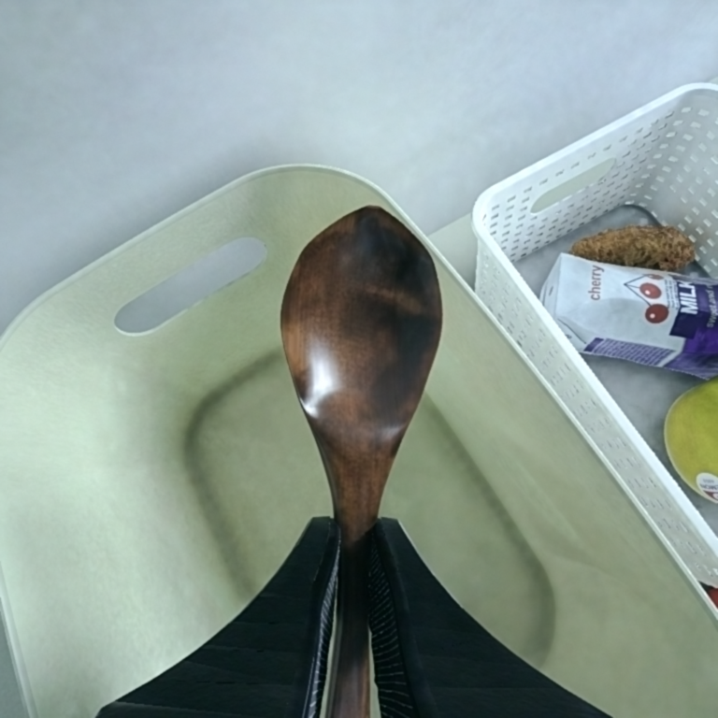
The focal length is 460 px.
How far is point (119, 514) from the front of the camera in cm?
21.0

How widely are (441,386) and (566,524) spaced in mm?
89

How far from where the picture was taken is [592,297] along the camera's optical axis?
0.241m

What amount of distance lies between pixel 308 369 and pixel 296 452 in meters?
0.185

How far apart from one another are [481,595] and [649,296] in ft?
0.592

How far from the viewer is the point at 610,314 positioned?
9.52 inches

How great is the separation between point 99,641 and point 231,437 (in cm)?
14.0

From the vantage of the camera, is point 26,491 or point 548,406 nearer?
point 548,406

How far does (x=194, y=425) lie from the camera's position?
0.298 m

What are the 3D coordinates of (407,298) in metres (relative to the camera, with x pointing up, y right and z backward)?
(0.016, 0.012, -0.118)

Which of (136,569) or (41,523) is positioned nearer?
(41,523)

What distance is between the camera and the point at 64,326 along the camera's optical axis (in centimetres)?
19.0

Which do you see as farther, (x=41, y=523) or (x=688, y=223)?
(x=688, y=223)

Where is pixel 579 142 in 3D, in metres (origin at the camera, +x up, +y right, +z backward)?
(0.109, 0.110, -0.230)

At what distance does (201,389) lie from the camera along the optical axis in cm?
29.1

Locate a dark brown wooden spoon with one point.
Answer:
(352, 386)

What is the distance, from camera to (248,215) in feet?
0.645

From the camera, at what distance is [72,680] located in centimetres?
14.8
